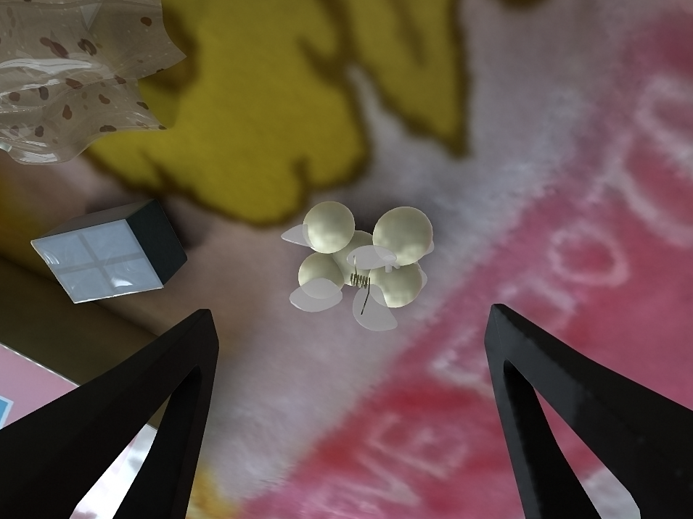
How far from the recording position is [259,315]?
193 mm

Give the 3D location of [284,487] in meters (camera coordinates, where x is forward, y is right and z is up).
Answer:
(0.247, -0.036, -0.130)

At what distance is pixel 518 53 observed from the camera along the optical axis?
0.14 metres

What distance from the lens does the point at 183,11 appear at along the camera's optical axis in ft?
0.46

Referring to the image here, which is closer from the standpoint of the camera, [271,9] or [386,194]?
[271,9]

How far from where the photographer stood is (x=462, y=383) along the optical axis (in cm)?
20.4

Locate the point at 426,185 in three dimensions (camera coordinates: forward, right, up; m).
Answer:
(0.163, 0.030, 0.028)

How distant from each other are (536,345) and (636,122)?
0.363ft

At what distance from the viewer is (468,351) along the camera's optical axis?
0.19m

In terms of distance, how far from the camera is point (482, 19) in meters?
0.14

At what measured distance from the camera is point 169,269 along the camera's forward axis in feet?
0.54

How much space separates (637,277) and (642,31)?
0.09m

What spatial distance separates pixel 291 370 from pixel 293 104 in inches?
4.69

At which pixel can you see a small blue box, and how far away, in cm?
[140,248], 15.3 cm

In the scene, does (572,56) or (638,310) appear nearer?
(572,56)

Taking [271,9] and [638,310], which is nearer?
[271,9]

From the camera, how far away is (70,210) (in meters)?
0.18

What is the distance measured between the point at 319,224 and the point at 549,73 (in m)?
0.10
